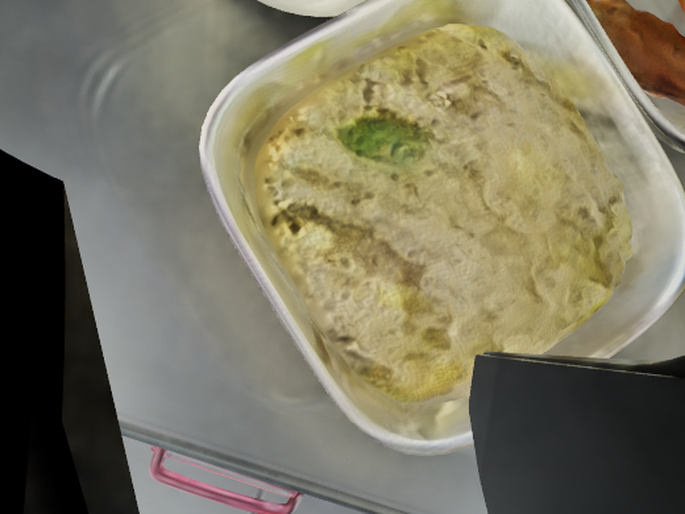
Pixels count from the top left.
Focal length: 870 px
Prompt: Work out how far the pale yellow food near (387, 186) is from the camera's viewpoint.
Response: Estimated at 0.287 metres.

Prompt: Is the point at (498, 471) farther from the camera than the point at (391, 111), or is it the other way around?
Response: The point at (391, 111) is further.

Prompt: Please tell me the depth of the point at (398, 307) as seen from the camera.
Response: I'd say 0.286 metres.

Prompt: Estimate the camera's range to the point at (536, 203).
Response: 0.291 metres, roughly.

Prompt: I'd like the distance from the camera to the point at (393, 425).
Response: I'd say 0.290 metres.

